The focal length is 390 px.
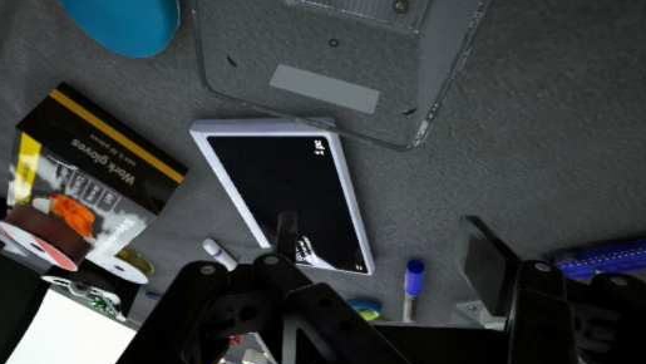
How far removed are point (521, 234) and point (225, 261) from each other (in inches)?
13.16

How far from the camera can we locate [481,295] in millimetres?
146

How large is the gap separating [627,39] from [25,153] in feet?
1.365

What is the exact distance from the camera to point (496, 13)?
196mm

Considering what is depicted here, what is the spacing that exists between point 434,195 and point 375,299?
0.217 metres

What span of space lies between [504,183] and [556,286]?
0.588 ft

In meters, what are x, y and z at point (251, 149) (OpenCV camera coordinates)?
(-0.055, -0.024, 0.297)

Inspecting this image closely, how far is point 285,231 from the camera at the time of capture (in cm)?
14.2

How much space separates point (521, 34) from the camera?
201mm

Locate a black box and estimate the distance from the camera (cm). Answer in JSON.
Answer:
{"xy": [64, 155], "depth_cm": 30.8}

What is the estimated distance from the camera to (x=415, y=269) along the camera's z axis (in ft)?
1.247

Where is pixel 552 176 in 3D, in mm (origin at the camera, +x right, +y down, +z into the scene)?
(146, -4, 263)

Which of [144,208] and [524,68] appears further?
[144,208]

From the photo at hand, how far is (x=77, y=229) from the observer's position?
417 millimetres

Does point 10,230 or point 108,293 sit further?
point 108,293

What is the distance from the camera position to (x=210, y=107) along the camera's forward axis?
302 millimetres

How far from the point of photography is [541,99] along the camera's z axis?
225 mm

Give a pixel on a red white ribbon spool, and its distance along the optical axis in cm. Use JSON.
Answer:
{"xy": [37, 231], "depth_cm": 39.4}

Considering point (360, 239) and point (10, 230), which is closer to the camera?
point (360, 239)
